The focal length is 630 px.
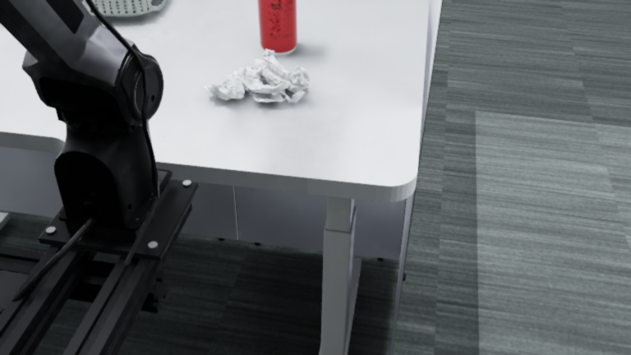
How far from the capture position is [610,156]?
6.588 feet

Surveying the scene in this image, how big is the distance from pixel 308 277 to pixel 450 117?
88.2cm

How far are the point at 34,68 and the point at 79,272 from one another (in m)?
0.204

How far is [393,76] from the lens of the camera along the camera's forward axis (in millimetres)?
907

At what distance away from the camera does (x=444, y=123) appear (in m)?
2.147

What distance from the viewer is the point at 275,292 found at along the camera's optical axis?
1559 mm

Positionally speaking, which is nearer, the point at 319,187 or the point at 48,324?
the point at 48,324

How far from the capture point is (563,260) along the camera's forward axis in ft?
5.412

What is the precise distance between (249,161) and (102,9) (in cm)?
44.7

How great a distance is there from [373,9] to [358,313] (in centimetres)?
74.7

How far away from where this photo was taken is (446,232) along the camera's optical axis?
1730 millimetres

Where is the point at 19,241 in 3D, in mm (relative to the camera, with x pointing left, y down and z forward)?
(793, 170, 1688)

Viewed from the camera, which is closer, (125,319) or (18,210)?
(125,319)

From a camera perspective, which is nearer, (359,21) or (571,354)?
(359,21)

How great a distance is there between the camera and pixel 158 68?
1.824 ft

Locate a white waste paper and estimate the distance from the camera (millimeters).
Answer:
(227,85), 845 millimeters

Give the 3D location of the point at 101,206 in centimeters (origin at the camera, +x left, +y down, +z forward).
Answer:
(19.4, 2.7, 57.3)

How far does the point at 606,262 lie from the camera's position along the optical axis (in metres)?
1.647
